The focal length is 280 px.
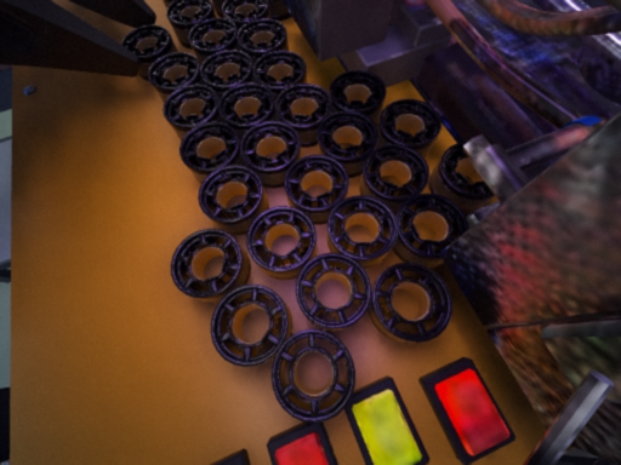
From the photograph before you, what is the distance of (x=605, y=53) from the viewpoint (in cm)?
9.5

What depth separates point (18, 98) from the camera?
15.5cm

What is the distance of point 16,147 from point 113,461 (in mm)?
154

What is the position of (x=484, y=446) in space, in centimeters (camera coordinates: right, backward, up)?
(5.1, -8.2, -6.2)

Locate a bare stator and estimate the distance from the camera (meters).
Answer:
(220, 135), 0.122 meters

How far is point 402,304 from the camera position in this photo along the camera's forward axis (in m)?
0.105

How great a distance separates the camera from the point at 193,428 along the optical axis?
0.094 meters

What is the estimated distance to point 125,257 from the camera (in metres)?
0.117

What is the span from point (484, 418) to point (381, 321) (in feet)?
0.134

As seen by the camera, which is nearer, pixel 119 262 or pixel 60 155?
pixel 119 262

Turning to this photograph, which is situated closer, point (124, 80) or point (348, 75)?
point (348, 75)

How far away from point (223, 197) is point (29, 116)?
0.126m

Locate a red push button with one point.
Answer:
(477, 415)

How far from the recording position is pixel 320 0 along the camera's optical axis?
10.6 centimetres

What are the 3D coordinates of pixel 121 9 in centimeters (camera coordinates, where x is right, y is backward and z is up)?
(-9.8, -14.5, 11.6)

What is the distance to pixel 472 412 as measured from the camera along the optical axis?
0.278 ft

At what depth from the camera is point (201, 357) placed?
10.2 cm

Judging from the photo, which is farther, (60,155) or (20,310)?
(60,155)
